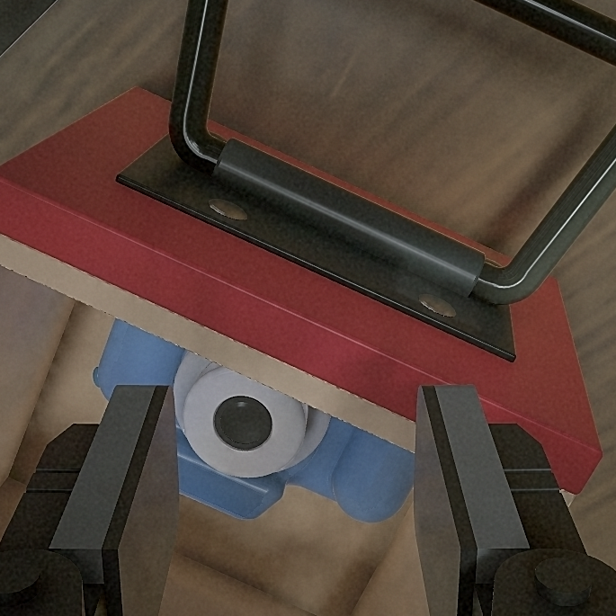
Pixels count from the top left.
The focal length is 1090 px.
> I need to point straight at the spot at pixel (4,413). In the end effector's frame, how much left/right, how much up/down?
Move 70 millimetres to the left and 52 millimetres down.
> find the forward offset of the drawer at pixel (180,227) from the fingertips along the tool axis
66 millimetres from the fingertips.
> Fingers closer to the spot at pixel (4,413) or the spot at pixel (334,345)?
The spot at pixel (334,345) is closer.
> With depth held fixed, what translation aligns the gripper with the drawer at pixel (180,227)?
21 millimetres to the left and 10 millimetres up.
